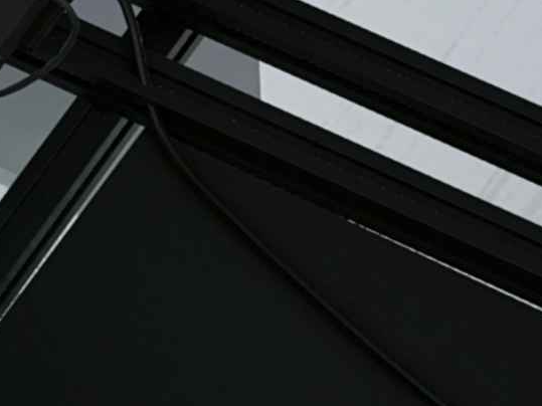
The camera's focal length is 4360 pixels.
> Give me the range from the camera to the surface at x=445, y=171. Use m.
3.34 m
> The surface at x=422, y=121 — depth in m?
2.44 m
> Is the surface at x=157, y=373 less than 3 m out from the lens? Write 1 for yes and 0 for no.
1
